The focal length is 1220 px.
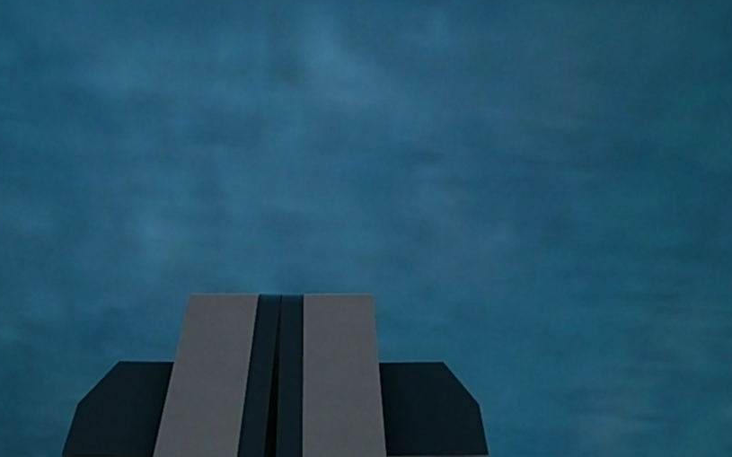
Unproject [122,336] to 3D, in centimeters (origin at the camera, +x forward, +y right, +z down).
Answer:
(17.2, -3.5, 1.5)

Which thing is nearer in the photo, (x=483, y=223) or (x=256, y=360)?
(x=256, y=360)

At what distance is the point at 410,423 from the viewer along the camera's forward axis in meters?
0.082

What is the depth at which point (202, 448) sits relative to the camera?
0.073 meters

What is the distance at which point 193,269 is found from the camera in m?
0.164

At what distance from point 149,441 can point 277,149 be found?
0.076 meters

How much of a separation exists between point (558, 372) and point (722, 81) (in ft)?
0.167

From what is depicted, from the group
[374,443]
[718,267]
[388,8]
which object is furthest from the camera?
[718,267]

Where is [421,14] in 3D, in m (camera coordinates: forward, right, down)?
(0.141, 0.006, -0.024)

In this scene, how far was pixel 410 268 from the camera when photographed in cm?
16.4

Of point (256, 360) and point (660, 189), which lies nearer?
point (256, 360)

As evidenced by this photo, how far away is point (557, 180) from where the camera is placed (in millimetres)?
155

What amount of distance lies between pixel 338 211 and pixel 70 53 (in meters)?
0.039

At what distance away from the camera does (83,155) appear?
0.501 feet

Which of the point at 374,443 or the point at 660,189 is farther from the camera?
the point at 660,189

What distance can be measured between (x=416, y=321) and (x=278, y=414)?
0.312 ft

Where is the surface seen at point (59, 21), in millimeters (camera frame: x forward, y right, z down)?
(141, -36, -24)

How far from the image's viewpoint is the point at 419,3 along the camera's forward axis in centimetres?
14.0

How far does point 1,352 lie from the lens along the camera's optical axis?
0.572 ft

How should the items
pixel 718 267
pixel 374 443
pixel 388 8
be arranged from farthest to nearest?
1. pixel 718 267
2. pixel 388 8
3. pixel 374 443

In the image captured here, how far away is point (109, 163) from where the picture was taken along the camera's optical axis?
0.504ft

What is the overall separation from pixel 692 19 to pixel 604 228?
0.031 metres
